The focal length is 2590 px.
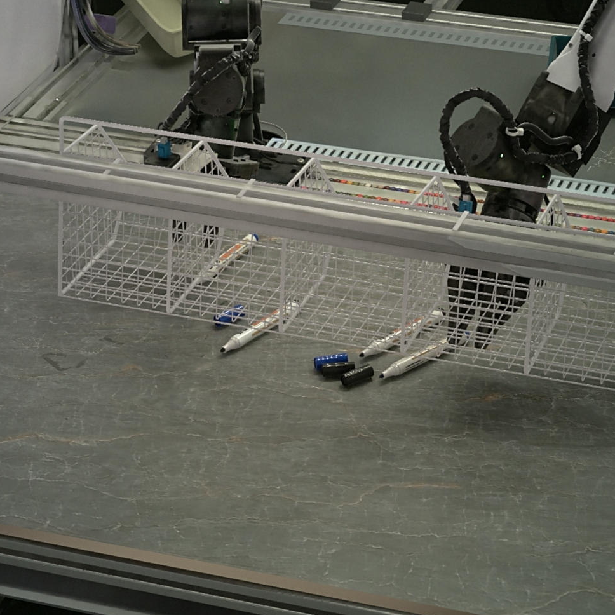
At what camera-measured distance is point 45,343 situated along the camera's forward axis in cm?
275.9

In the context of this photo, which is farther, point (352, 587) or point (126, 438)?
point (126, 438)

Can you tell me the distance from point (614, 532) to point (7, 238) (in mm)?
878

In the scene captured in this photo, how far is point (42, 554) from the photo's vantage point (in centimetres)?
246.4

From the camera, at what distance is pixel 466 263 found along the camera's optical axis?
2142mm

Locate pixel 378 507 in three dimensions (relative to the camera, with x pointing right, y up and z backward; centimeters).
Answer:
(6.8, -19.2, -247.6)

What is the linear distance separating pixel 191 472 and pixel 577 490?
376 millimetres

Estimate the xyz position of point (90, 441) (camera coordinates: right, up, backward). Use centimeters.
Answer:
(-21.7, -13.4, -258.9)

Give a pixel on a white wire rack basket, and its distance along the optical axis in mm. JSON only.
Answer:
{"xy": [66, 288], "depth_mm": 2327}

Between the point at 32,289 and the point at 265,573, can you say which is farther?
the point at 32,289

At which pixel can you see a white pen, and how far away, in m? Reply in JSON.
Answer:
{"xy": [235, 340], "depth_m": 2.732}

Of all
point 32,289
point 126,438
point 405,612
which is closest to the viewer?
point 405,612

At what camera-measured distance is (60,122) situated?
225.2 centimetres

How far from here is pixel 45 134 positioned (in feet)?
10.527

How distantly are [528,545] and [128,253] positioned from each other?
0.716 metres

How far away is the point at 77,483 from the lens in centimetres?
252.3

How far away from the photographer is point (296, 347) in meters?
2.740

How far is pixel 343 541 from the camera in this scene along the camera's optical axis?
2.428 meters

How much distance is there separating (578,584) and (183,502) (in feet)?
1.292
